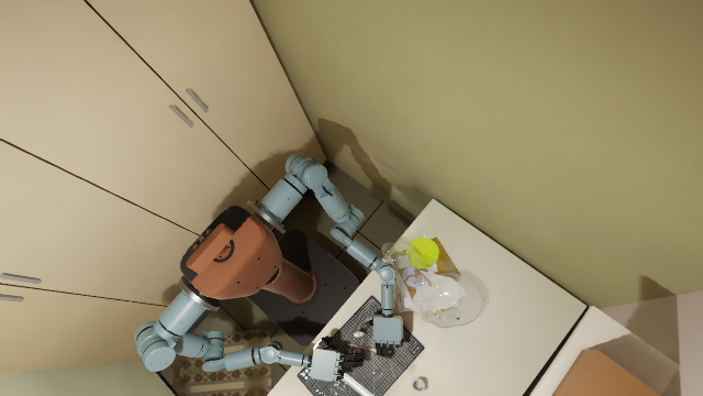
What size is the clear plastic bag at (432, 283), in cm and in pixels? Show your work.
Real size ≈ 43.2 cm
Endpoints: (398, 241), (466, 323)
Apparent size = √((466 − 398)² + (323 − 241)²) = 107 px
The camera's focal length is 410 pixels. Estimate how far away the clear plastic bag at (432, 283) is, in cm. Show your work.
Distance = focal length × real size ÷ apparent size = 410 × 43.2 ÷ 107 = 165.5 cm
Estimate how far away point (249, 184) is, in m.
2.14
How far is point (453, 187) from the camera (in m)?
1.62
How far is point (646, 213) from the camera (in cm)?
92.8
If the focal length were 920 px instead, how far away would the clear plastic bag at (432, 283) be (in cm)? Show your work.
Distance = focal length × real size ÷ apparent size = 920 × 43.2 ÷ 107 = 371.4 cm
